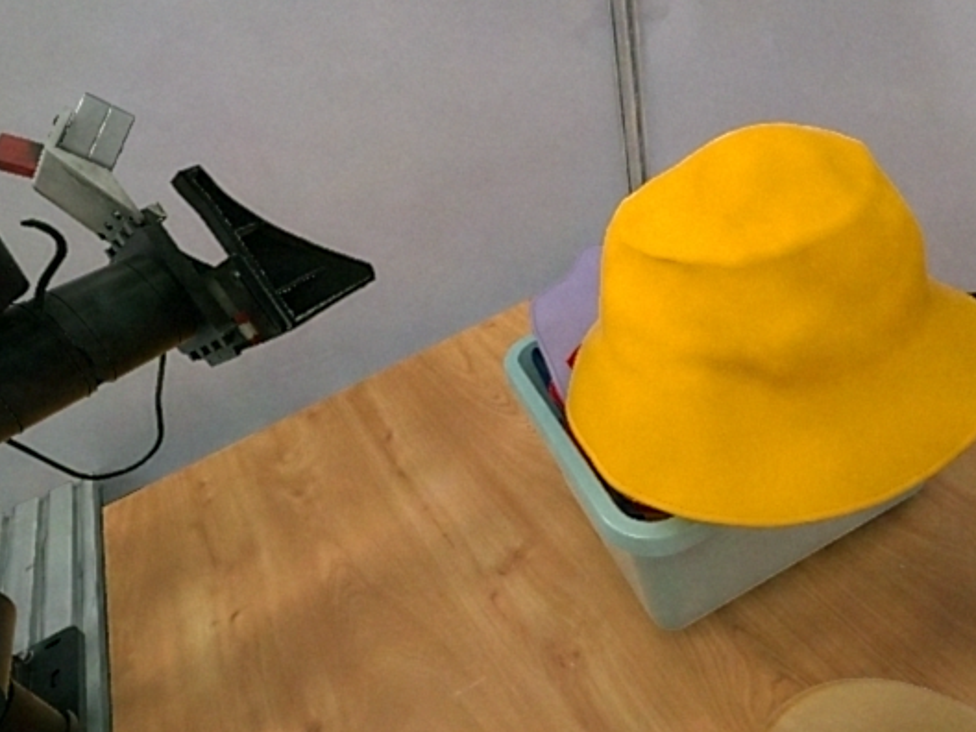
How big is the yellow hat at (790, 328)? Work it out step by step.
True size ≈ 20.3 cm
Edges: (599, 472), (920, 231)
Apparent size = √((920 - 599)² + (472 - 231)²) = 401 px
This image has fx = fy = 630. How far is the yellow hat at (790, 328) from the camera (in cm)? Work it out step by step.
Depth = focal length · true size / apparent size = 630 · 20.3 / 401 = 31.9 cm
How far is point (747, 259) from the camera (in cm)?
29.6
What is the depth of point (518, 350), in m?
0.470
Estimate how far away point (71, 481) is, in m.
0.644
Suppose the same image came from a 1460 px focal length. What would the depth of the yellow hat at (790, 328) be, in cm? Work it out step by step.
Depth = focal length · true size / apparent size = 1460 · 20.3 / 401 = 73.9 cm
